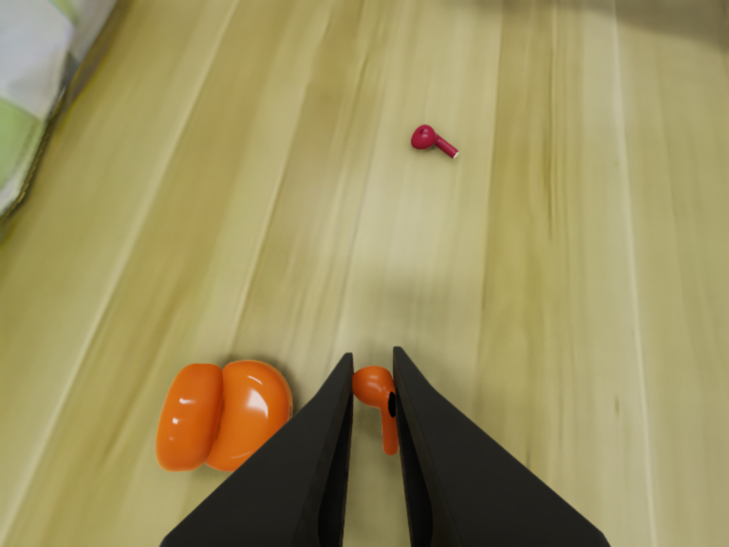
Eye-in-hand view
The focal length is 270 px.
Query: Camera-to-spot at pixel (177, 242) range, in millimeters?
Result: 174
Query: What's the depth to the magenta earbud at (425, 132), in millimeters?
Result: 180
Query: Report the point-to-point distance between the orange charging case at (216, 416) and the magenta earbud at (425, 132). [millimeters]
Result: 199
